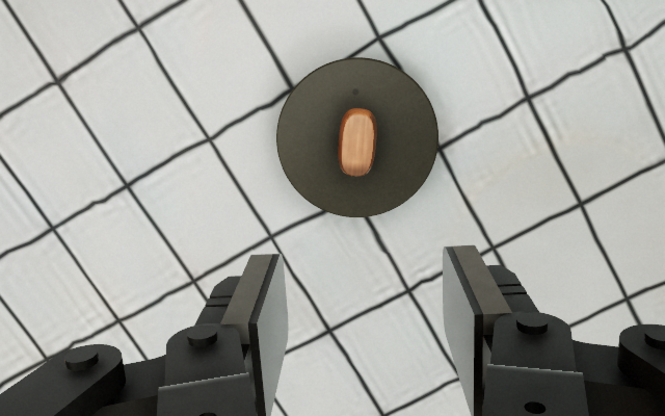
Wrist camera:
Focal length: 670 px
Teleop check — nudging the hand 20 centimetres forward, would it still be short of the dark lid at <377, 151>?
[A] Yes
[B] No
B
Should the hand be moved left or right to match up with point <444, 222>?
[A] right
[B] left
A
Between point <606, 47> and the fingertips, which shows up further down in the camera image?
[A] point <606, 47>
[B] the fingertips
B
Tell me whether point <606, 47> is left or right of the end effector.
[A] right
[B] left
A
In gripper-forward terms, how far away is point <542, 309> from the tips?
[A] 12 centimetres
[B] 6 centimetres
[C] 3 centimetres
A
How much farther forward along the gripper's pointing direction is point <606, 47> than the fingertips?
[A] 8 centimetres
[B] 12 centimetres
B
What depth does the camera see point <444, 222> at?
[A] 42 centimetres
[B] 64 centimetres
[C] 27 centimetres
C
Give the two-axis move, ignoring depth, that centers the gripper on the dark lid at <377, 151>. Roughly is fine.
1 centimetre to the right / 1 centimetre up
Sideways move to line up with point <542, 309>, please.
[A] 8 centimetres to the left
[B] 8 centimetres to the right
B
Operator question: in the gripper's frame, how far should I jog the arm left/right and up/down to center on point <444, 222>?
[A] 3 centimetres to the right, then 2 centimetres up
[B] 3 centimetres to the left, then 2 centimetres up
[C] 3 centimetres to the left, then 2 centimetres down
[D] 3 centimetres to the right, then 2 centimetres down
D
